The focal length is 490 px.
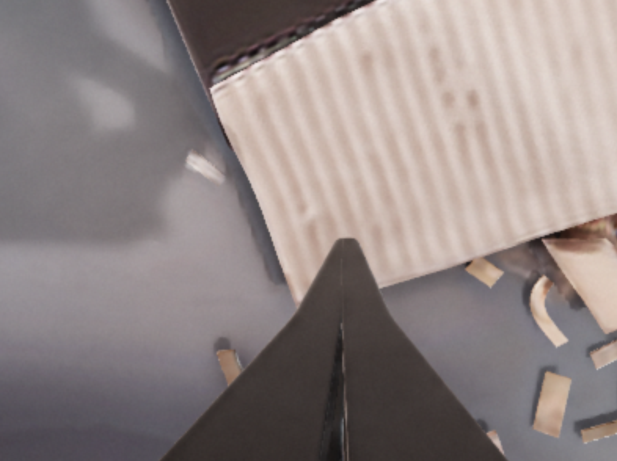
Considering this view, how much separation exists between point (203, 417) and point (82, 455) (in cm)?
13.8

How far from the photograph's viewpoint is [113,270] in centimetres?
16.6

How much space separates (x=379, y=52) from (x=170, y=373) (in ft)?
0.390

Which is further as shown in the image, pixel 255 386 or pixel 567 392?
pixel 567 392

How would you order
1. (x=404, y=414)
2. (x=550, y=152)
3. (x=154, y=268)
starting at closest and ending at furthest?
1. (x=404, y=414)
2. (x=550, y=152)
3. (x=154, y=268)

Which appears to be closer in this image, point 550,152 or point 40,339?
point 550,152

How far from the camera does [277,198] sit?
0.484 feet

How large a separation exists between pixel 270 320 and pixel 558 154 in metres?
0.101

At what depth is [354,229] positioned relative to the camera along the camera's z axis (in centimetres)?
14.5

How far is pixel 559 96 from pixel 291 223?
86 millimetres

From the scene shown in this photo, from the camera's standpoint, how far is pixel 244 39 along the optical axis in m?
0.143

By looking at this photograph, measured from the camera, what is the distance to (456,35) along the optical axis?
13.1 centimetres

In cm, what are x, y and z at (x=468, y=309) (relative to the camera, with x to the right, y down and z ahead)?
(5.1, 2.5, 15.5)

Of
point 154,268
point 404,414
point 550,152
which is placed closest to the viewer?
point 404,414

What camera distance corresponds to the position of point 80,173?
0.165 metres

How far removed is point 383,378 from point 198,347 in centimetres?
11.4

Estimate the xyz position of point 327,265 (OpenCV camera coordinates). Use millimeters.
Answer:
(4, 6, 93)

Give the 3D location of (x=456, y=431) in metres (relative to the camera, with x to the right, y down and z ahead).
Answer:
(0.016, 0.021, 0.053)

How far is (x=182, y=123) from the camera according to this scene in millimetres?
161

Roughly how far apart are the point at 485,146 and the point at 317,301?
8.3cm

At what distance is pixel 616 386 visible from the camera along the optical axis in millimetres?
151

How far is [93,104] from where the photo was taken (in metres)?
0.164
